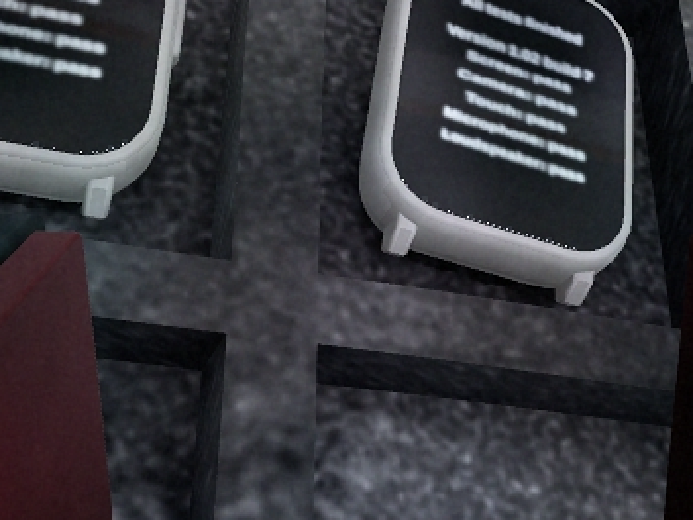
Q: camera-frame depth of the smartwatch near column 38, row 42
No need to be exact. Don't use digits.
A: Thirteen centimetres.
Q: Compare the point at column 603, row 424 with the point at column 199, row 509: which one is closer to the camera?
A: The point at column 199, row 509.
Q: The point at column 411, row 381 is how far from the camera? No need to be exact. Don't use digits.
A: Thirteen centimetres.
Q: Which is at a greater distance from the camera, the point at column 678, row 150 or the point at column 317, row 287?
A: The point at column 678, row 150.
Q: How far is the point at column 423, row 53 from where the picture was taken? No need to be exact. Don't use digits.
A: Fourteen centimetres.
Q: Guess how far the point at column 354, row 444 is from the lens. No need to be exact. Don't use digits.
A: Thirteen centimetres.
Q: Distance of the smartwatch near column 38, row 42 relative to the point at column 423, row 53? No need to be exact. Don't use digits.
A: Five centimetres.
